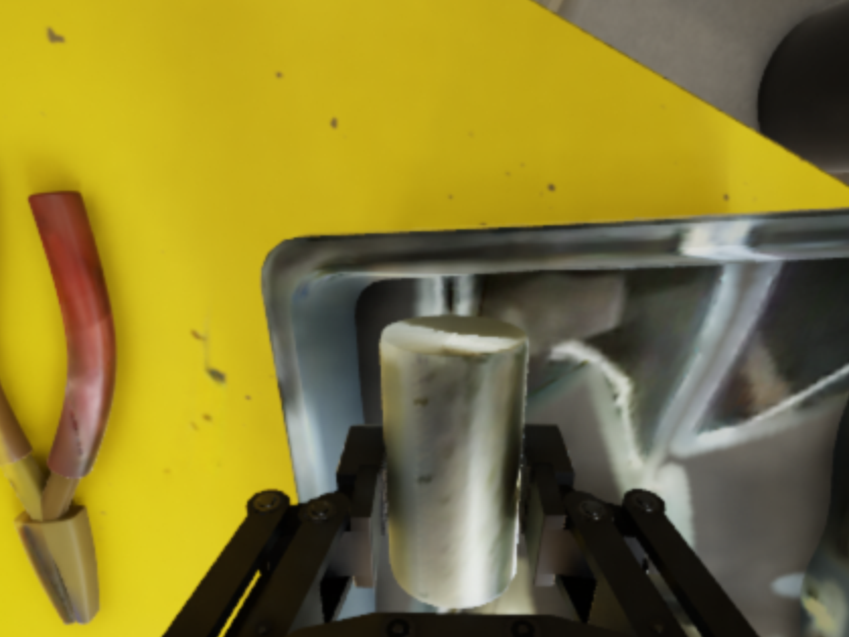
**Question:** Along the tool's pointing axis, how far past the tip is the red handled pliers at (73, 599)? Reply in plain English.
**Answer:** Something like 6.0 cm.

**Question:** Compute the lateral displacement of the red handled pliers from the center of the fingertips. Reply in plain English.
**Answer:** It's 16.5 cm left.

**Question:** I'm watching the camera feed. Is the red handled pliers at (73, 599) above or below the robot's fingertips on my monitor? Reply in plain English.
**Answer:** The red handled pliers at (73, 599) appears below the robot's fingertips in the photo.

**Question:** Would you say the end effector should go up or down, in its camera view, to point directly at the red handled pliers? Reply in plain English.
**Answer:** Shift down.

